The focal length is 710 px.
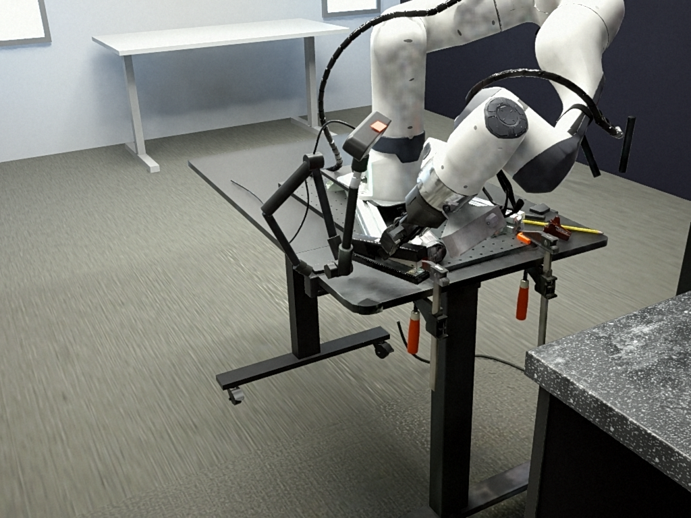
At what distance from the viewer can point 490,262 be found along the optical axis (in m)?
1.375

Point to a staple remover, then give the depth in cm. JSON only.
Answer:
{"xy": [561, 234], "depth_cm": 145.4}

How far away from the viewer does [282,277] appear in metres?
3.053

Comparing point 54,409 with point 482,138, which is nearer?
point 482,138

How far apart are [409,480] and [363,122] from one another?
117.5cm

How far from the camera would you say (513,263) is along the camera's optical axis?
1.370m

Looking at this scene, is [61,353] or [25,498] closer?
[25,498]

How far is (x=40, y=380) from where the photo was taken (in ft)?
7.855

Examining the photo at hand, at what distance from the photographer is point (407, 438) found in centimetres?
207.8

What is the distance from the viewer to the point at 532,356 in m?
0.894

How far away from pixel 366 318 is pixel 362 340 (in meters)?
0.323

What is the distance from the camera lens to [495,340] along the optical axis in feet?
8.362

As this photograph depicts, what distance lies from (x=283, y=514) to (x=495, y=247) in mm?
910

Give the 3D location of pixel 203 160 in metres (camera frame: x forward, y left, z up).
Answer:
(2.010, 0.400, 0.276)

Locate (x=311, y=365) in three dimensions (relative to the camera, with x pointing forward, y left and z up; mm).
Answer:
(2432, 116, -364)

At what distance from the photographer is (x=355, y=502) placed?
6.068ft

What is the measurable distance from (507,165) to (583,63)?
0.223 metres

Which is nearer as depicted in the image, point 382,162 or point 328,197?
point 382,162
